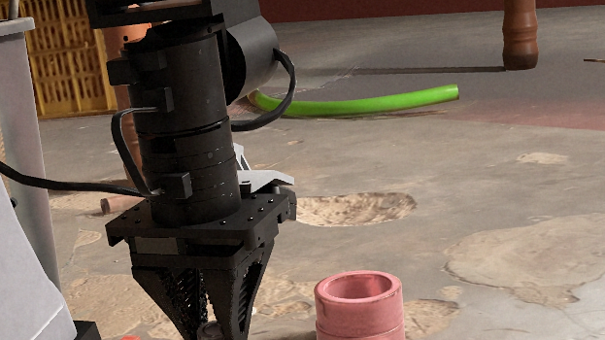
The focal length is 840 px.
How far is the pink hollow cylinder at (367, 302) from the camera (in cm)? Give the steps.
Actual size ≈ 6.9 cm
Edges: (315, 306), (402, 300)
Size in pixels = √((402 - 315)² + (306 - 300)²) = 87 px
Depth = focal length × actual size / size in pixels = 840 × 6.9 / 87 = 66.6 cm
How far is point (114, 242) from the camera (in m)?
0.53
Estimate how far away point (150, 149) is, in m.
0.49
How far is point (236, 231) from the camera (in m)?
0.48
